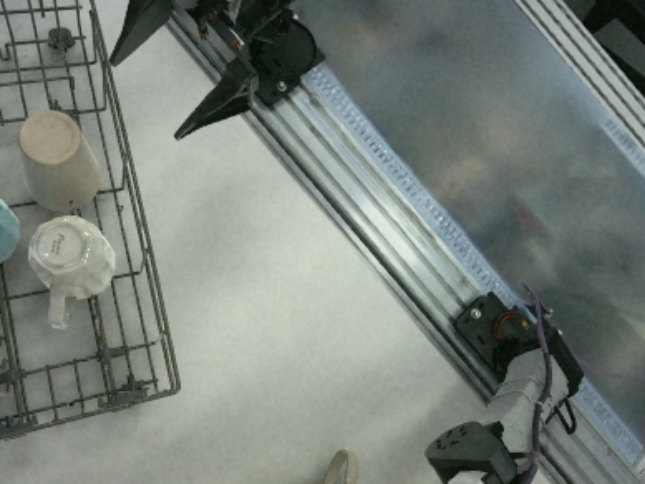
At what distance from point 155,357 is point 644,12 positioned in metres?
1.504

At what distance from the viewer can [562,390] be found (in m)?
0.792

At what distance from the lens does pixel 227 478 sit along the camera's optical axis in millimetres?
807

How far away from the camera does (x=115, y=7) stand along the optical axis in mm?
909

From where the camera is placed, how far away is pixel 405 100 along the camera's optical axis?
1.029 meters

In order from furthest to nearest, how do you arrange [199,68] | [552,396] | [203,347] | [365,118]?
[365,118], [199,68], [203,347], [552,396]

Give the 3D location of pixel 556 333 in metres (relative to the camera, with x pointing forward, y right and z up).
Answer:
(0.837, 0.297, -0.117)

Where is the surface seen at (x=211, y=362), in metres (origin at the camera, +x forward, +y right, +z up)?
(0.834, -0.143, -0.154)

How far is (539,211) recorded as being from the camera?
1059 mm

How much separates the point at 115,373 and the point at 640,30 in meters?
1.555

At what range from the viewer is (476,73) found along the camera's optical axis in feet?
3.565

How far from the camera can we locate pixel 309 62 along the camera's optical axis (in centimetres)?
97.6

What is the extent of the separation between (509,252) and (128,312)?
0.578 meters

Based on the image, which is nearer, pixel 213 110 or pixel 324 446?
pixel 213 110

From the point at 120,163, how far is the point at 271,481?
45.6cm

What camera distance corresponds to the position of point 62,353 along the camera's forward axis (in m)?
0.781

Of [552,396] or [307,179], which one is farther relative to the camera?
[307,179]
